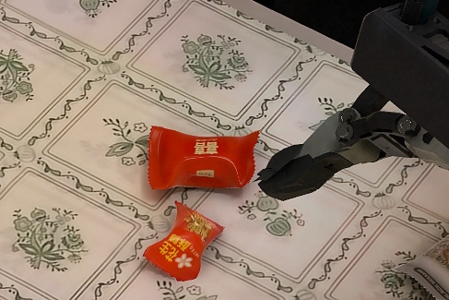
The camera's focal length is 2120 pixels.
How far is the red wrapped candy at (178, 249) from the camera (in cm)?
126.0
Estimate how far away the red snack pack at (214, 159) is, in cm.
128.0
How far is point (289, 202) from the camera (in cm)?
126.2
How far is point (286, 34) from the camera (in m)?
1.358
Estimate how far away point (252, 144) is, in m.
1.270
